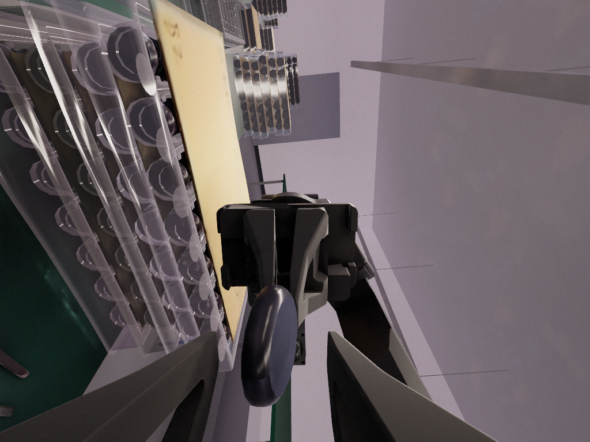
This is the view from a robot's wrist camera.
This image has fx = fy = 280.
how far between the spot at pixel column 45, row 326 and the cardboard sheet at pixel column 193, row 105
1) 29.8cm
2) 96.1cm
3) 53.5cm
1
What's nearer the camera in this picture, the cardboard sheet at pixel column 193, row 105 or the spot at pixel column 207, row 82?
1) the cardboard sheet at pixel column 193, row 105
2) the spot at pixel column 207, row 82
1
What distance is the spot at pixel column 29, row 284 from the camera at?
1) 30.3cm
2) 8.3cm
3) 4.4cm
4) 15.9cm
1
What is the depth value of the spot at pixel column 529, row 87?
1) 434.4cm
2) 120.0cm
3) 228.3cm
2
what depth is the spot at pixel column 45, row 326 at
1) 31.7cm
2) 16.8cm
1
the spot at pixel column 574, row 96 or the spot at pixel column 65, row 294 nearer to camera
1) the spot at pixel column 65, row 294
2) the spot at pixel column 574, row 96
1
